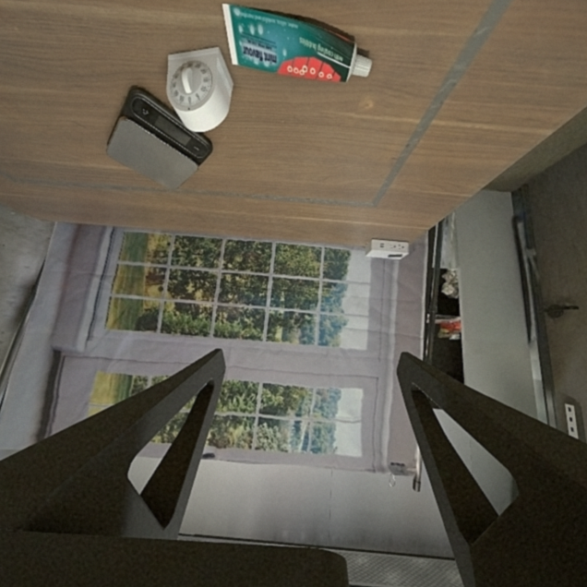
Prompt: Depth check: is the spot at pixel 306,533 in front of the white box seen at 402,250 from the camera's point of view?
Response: no

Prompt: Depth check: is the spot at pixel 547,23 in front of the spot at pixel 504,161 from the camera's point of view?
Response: yes

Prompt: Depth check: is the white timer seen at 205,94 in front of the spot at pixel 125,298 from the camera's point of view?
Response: yes

